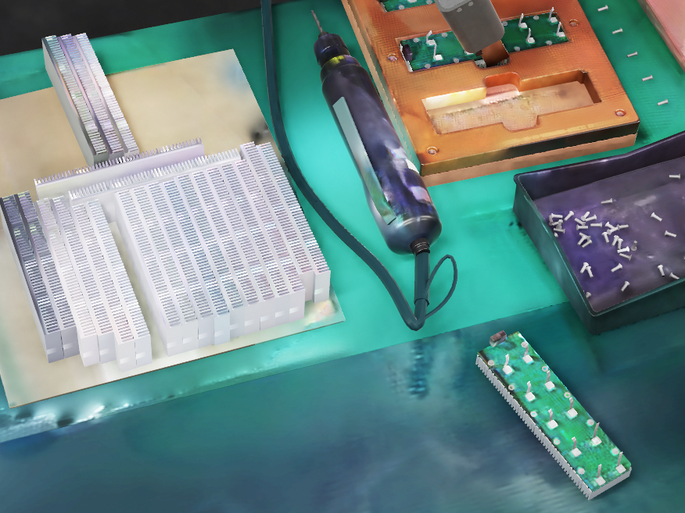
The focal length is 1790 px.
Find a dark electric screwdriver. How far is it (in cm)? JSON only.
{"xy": [356, 126], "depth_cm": 171.1}
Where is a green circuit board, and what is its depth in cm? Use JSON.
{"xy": [589, 468], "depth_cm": 151.9}
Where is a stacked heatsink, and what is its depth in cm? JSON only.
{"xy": [107, 243], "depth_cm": 162.5}
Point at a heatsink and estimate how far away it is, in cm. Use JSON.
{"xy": [96, 113], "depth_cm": 171.6}
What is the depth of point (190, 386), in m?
1.59
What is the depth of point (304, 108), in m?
1.79
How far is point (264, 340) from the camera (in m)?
1.61
